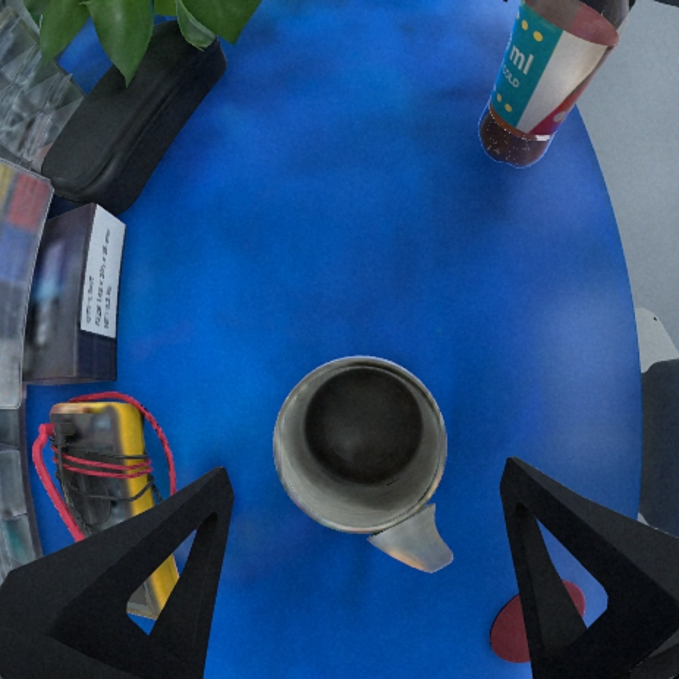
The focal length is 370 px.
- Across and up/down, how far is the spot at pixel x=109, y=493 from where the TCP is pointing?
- left: 18.0 centimetres and down: 9.3 centimetres
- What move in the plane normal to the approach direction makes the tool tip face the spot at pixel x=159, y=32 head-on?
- left: 21.0 centimetres and up: 27.7 centimetres
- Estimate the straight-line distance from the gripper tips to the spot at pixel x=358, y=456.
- 13.2 centimetres
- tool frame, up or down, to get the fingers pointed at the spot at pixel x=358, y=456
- down
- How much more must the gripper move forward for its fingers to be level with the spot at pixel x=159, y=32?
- 25.9 centimetres
